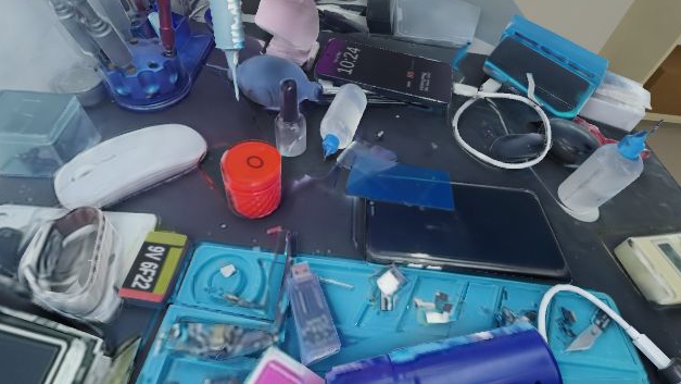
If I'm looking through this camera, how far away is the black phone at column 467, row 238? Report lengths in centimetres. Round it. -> About 27cm
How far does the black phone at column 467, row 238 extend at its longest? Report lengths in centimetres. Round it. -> About 15cm
